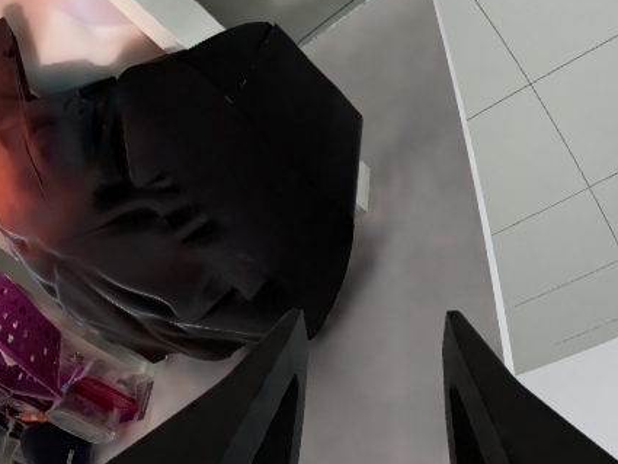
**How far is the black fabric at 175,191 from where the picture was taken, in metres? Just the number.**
0.323

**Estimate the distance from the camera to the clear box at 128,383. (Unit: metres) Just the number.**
0.607

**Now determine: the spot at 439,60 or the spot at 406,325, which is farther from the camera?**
spot at 439,60

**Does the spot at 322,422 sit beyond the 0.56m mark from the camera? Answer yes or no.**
No.

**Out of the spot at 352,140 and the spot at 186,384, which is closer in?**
spot at 352,140

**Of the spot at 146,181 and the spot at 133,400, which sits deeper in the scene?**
spot at 133,400

